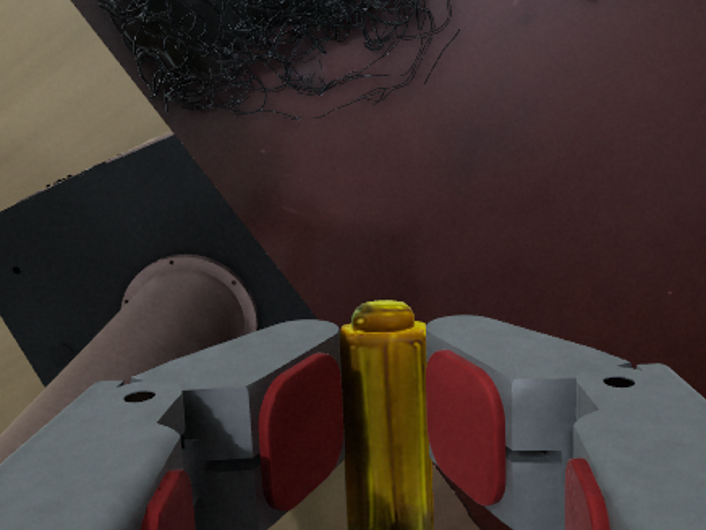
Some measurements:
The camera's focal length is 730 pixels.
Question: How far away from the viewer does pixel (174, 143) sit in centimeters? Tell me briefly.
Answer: Around 97.7 cm.

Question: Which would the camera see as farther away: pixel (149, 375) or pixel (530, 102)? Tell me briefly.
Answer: pixel (530, 102)

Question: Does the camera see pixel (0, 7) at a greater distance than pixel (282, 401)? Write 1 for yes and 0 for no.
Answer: 1

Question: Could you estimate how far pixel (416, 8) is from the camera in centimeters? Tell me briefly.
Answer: Looks like 40.8 cm.

